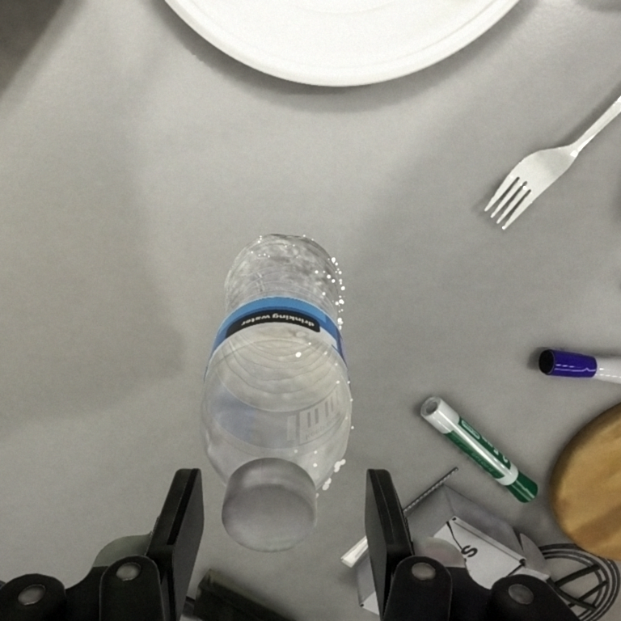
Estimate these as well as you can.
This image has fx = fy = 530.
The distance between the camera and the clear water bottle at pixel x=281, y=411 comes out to 179 mm.
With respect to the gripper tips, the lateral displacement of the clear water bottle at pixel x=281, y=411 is 1 mm left.
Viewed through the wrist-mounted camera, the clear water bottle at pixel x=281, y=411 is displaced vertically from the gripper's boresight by 16 mm up.
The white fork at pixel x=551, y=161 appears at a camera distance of 306 mm.
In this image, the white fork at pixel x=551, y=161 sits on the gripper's right.
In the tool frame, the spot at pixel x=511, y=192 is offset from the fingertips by 130 mm right, 76 mm up and 181 mm forward.
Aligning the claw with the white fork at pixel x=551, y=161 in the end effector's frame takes 149 mm right and 94 mm up.
